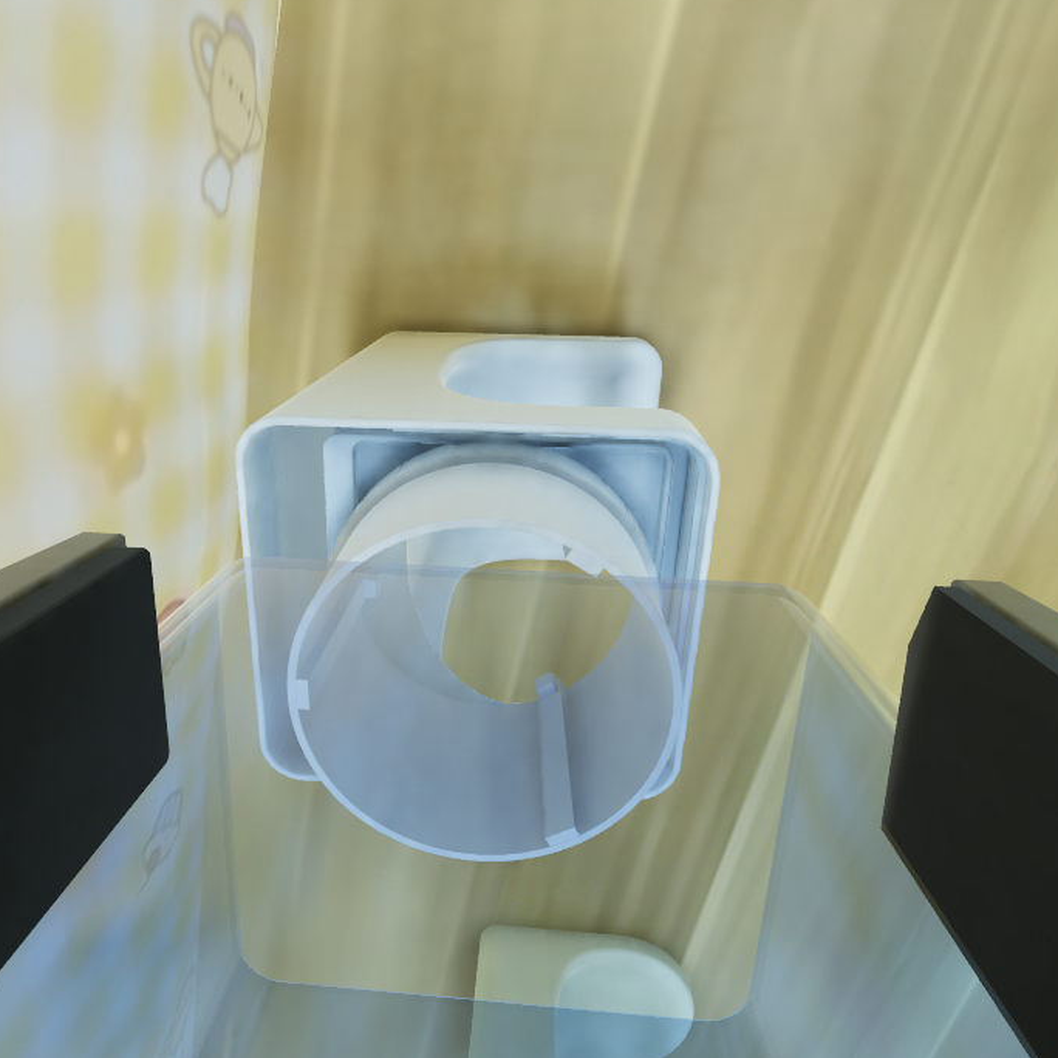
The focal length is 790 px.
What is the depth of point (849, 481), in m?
0.370
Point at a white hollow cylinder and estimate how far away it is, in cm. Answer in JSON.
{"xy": [593, 523], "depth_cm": 16.7}
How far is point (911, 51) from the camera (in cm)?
30.8
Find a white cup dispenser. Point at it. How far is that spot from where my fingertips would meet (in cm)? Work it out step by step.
Where the fingertips would meet: at (514, 681), depth ≈ 7.4 cm
White cup dispenser: at (563, 387), depth ≈ 35.8 cm
Forward = object depth - fingertip depth = 35.8 - 7.4 = 28.4 cm
Right of the fingertips ≈ 4.2 cm
Down from the fingertips ≈ -8.5 cm
Total distance = sqrt(forward^2 + right^2 + down^2) = sqrt(28.4^2 + 4.2^2 + (-8.5)^2) = 29.9 cm
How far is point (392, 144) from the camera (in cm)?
33.4
